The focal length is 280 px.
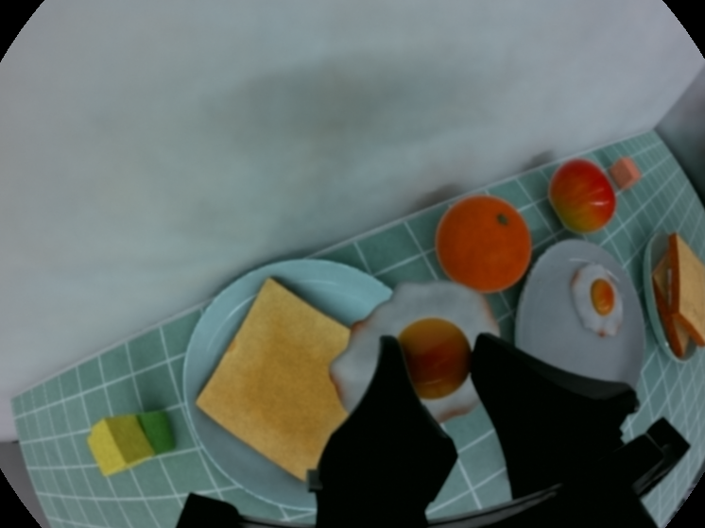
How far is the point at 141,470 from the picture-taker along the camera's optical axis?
155 millimetres

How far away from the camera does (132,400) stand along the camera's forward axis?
0.179 meters

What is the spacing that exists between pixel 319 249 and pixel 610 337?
0.993 ft

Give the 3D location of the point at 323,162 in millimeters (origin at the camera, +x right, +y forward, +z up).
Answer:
(-15, 137, 52)

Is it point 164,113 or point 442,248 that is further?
point 442,248

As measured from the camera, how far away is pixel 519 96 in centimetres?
14.0

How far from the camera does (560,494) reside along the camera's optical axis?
0.021m

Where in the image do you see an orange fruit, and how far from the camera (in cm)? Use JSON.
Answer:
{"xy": [480, 259], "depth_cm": 16.4}

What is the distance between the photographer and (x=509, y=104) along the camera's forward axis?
145mm

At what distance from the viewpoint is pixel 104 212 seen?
0.294 feet

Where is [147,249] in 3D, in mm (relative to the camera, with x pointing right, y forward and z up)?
(-114, 127, 8)

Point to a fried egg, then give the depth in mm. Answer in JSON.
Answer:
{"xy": [596, 309], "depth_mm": 191}

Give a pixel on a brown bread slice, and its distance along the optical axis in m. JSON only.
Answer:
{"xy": [671, 256], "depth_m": 0.180}

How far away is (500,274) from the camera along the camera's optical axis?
164 millimetres

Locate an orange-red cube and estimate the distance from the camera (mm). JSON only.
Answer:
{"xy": [620, 175], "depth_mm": 250}

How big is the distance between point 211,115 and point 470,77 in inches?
4.89

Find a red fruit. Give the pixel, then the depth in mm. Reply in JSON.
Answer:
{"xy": [574, 179], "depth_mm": 187}

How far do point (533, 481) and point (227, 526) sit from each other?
0.085 meters

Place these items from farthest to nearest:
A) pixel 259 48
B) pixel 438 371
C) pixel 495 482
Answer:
pixel 495 482
pixel 438 371
pixel 259 48

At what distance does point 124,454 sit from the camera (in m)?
0.108

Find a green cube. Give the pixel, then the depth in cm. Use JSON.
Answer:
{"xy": [150, 420], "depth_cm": 15.3}

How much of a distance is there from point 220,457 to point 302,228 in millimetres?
179

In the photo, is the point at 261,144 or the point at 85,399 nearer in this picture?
the point at 261,144
